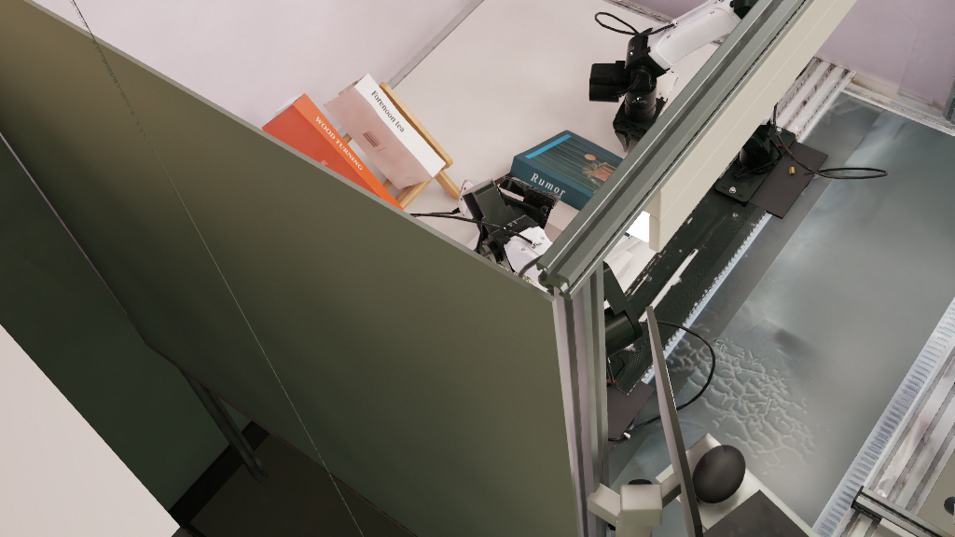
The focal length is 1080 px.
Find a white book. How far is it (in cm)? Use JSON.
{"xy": [356, 119], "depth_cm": 201.9}
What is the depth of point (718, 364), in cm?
184.7
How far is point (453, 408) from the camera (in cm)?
118.5
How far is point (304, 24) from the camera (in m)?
2.054
